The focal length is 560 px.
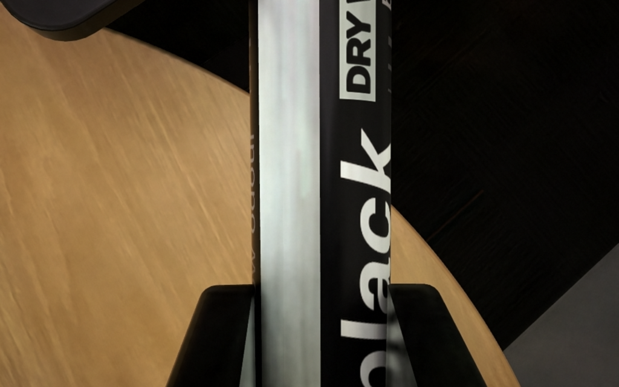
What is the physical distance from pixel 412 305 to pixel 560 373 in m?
0.880

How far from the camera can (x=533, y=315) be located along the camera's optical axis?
1.006 metres

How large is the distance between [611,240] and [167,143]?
958 millimetres

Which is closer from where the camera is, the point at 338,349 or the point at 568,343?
the point at 338,349

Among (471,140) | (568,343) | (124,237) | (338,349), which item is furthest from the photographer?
(471,140)

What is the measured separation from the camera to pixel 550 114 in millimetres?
1011

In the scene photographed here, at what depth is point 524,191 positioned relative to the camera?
1.006 meters

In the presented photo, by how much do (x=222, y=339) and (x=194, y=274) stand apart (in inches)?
9.91

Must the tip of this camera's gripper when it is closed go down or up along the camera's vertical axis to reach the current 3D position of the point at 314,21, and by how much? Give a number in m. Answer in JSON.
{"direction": "up", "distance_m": 0.039}

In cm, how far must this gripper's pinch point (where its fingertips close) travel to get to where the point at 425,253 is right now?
24.3

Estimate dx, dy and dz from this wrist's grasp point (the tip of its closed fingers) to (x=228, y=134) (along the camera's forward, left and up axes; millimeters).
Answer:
(228, 45, 52)

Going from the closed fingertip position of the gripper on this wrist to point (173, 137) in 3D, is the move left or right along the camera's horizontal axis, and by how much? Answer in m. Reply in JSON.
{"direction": "left", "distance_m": 0.073}

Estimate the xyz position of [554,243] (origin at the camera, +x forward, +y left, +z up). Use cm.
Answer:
(101.0, -43.8, -8.9)

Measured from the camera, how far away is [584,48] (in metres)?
1.017

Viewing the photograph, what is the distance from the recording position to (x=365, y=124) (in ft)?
0.204

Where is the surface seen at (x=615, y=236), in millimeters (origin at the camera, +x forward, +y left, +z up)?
(1018, -553, -77)

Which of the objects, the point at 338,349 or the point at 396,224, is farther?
the point at 396,224

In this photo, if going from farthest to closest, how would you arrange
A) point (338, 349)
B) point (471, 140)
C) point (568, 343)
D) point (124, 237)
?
1. point (471, 140)
2. point (568, 343)
3. point (124, 237)
4. point (338, 349)

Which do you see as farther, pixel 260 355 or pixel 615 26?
pixel 615 26

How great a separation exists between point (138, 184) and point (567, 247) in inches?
35.83

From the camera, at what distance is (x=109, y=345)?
29.4 centimetres

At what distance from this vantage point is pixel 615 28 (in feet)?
3.350

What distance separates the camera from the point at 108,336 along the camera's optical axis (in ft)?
0.965

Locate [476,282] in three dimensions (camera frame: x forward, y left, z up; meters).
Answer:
(0.999, -0.296, -0.157)

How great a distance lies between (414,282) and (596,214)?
846 millimetres

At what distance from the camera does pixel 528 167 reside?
3.304 ft
